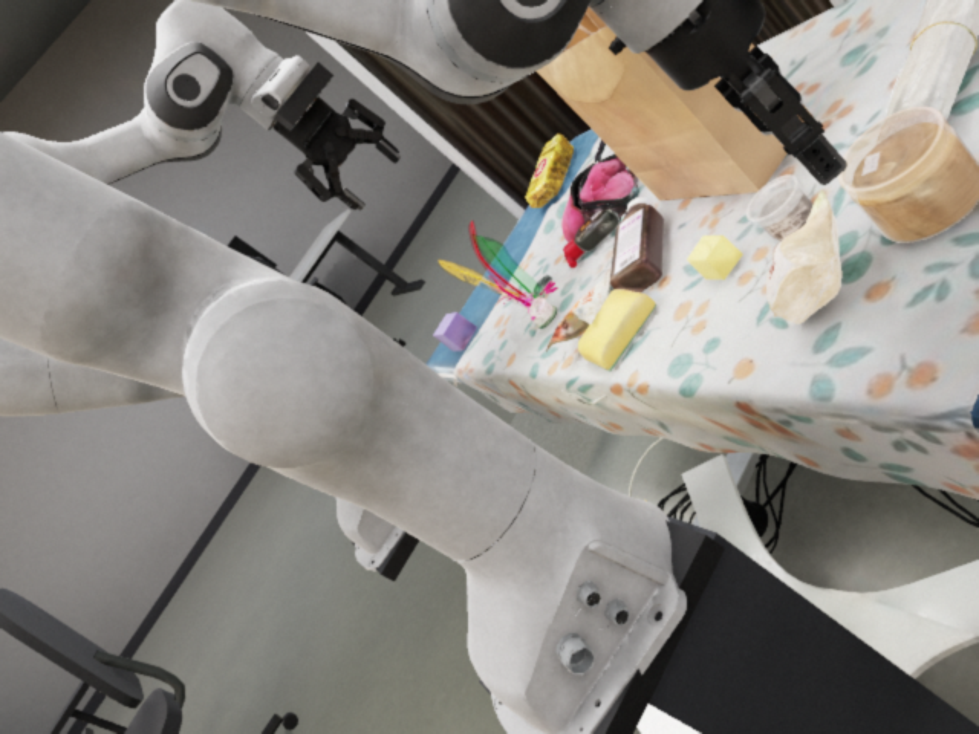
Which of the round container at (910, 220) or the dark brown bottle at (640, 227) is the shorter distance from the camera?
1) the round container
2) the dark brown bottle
1)
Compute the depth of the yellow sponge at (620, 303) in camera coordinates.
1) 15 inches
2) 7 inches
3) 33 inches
3)
